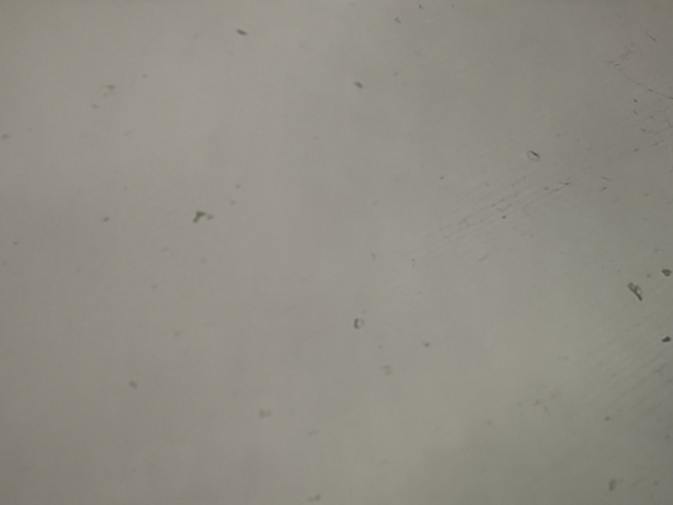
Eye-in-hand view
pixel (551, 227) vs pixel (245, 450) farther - Pixel (551, 227)
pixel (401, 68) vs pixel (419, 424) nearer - Pixel (419, 424)
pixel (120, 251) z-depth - 29.8 cm
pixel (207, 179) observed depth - 31.5 cm
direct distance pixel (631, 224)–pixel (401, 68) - 11.1 cm
